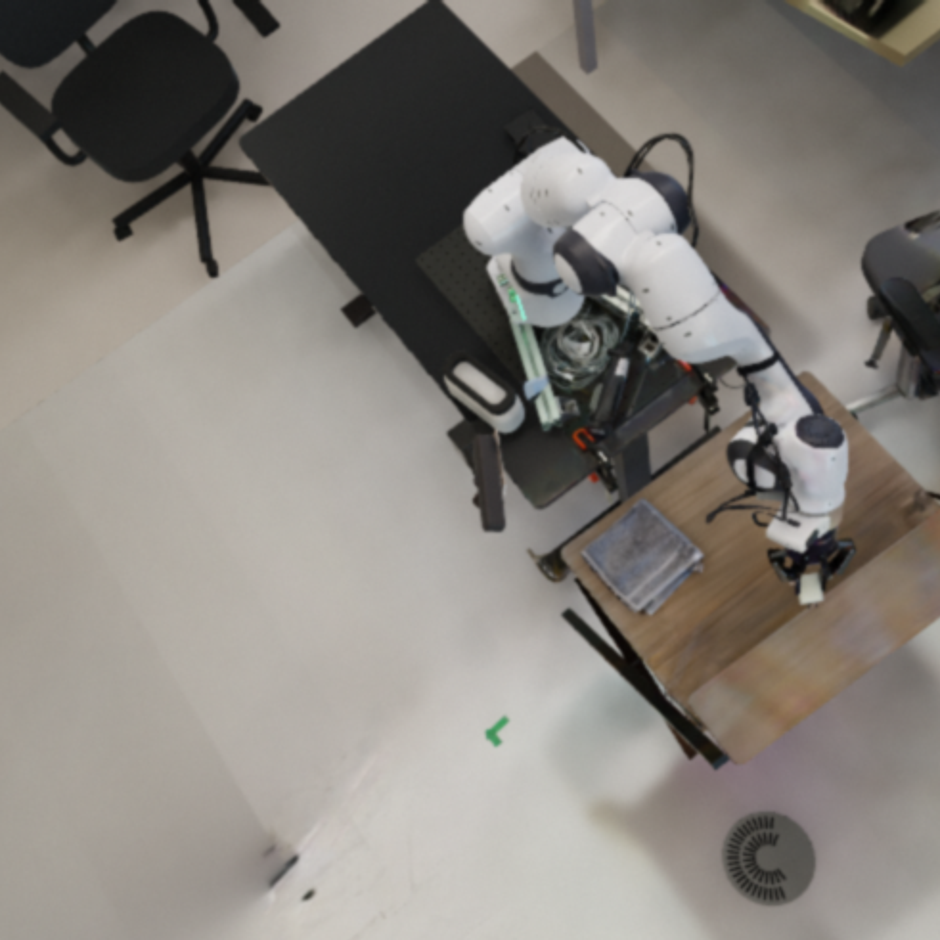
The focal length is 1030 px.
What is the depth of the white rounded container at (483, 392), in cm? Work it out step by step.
True size ≈ 19.6 cm
Endpoints: (444, 361), (522, 422)
Size in pixels = sqrt((522 - 444)^2 + (422 - 361)^2) = 99 px
Distance from the camera = focal length * true size / size in pixels = 1030 * 19.6 / 99 = 203.9 cm
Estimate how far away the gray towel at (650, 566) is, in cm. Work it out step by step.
True size ≈ 17.8 cm
Endpoints: (612, 522), (673, 591)
Size in pixels = sqrt((673 - 612)^2 + (591 - 522)^2) = 92 px
Distance from the camera = focal length * true size / size in pixels = 1030 * 17.8 / 92 = 199.3 cm
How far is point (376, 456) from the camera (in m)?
2.971
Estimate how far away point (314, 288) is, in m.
3.178
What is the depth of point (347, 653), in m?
2.808
